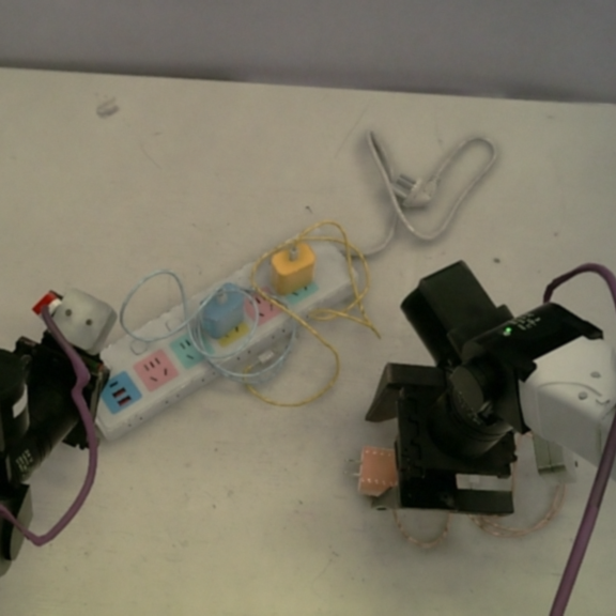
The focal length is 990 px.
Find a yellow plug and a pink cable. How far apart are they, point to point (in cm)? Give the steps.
Yellow plug: pixel (290, 279), depth ≈ 97.4 cm
Pink cable: pixel (542, 523), depth ≈ 90.9 cm
Gap in the image plane ≈ 32.0 cm
Depth gap = 97.4 − 90.9 = 6.5 cm
Distance = √(gap in the image plane² + depth gap²) = √(32.0² + 6.5²) = 32.7 cm
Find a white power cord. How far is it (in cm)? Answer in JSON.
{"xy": [418, 198], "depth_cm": 105.9}
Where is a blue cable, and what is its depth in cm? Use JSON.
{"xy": [124, 327], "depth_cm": 86.4}
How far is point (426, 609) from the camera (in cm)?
88.3
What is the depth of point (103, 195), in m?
1.103
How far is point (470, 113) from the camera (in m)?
1.140
